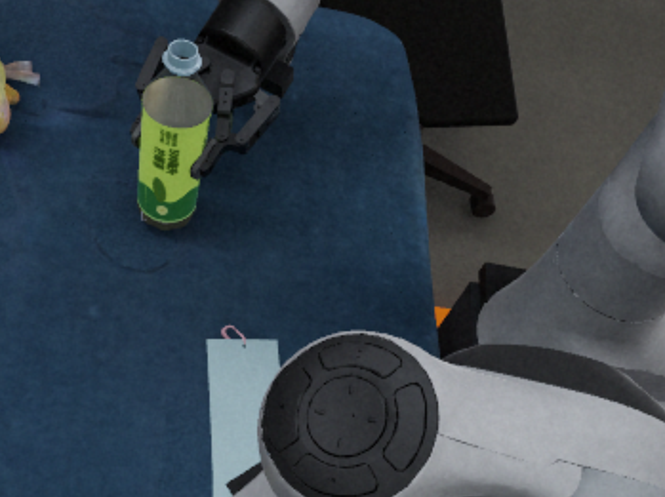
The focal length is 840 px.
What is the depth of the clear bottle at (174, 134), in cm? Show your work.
Actual size ≈ 5.9 cm
Edge pixels: (141, 133), (207, 136)
Size in the image = √((207 - 141)² + (136 - 133)²) = 66 px
Depth = focal length · actual size / size in the image = 840 · 5.9 / 66 = 75.1 cm
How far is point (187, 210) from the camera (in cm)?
83.6
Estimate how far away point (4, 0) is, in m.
1.004
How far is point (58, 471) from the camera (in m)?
0.723
